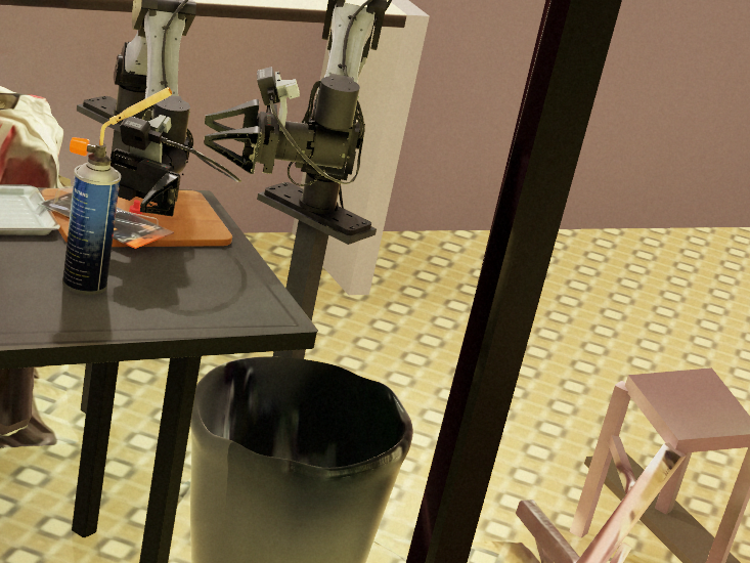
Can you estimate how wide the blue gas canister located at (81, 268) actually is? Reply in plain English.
I'd put it at 0.07 m.

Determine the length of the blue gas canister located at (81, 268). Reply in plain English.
It's 0.20 m long.

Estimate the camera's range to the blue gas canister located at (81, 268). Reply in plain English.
About 2.38 m from the camera.

